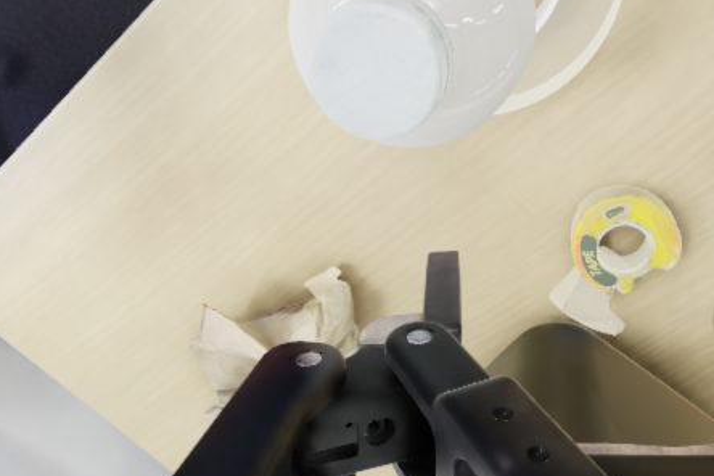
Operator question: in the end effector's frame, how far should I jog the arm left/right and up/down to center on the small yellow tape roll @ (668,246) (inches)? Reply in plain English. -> The sideways and vertical offset from the gripper's axis to the small yellow tape roll @ (668,246) is 2.8 in to the right and 2.5 in down.
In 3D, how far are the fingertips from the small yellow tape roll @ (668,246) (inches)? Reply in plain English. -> Straight-line range from the fingertips to the small yellow tape roll @ (668,246): 7.4 in.
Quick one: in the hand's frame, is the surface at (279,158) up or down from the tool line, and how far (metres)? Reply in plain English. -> For the arm to point straight at the surface at (279,158), its up/down shift in gripper coordinates is 0.027 m down.
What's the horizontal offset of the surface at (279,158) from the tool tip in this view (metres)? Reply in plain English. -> The TCP must translate sideways to align with the surface at (279,158), by 0.124 m to the left.
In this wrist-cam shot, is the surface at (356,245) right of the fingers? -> No.
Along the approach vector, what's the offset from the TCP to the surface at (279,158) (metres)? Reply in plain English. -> The approach depth from the fingertips to the surface at (279,158) is about 0.193 m.
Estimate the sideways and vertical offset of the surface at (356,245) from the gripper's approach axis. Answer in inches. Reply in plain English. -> To center the surface at (356,245) on the tool axis, the gripper moves 3.4 in to the left and 3.0 in down.
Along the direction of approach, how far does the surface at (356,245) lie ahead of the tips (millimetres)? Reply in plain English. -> The remaining forward travel before the fingers are even with the surface at (356,245) is 193 mm.
